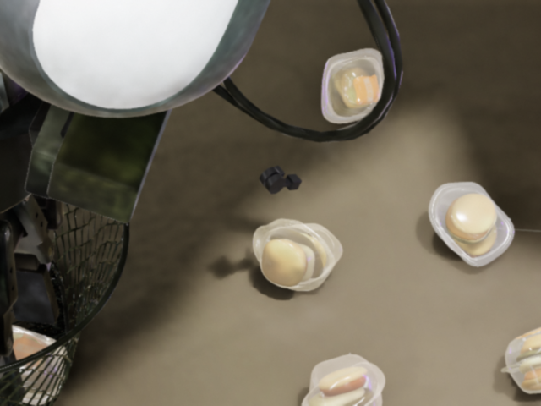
Point (189, 322) and the black wire mesh basket seen at (94, 304) are 11 cm apart.
Point (165, 240) lies at a distance from point (204, 376) of about 9 cm.
Seen from the camera, the translucent plastic food package seen at (485, 232) lies at a depth of 101 cm.
The z-distance from the camera to the black wire mesh basket seen at (94, 304) is 90 cm.
The range from the camera to point (342, 212) is 105 cm.
The camera is separated from point (147, 117) by 80 cm.
The camera sees point (189, 322) at a depth of 100 cm.
